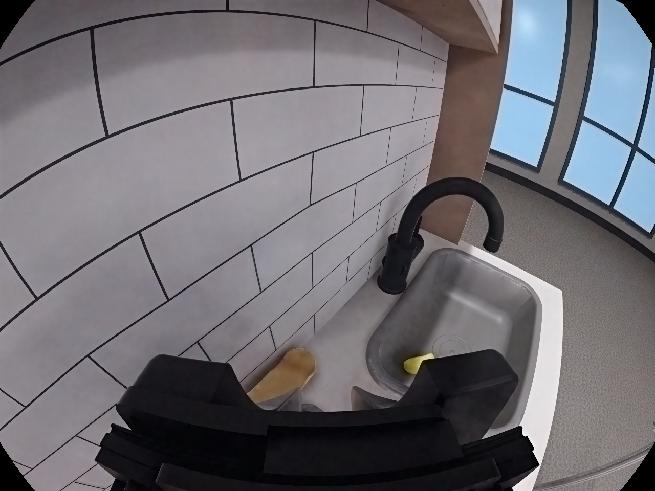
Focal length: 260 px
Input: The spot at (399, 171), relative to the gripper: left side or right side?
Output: right
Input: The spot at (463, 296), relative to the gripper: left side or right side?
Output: right
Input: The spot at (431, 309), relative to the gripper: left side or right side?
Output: right
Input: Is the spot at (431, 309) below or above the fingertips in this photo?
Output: above
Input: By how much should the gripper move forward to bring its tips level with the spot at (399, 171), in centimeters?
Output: 16.4 centimeters
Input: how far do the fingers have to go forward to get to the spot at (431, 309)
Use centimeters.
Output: 20.1 centimeters
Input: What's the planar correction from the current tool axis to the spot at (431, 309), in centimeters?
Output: right by 15.8 centimeters; down by 7.9 centimeters
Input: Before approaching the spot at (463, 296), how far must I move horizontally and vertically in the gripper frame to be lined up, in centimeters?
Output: right by 21.8 centimeters; down by 6.8 centimeters
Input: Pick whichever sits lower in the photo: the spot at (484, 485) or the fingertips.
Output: the spot at (484, 485)
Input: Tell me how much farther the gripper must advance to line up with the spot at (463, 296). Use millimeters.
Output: 214 millimeters
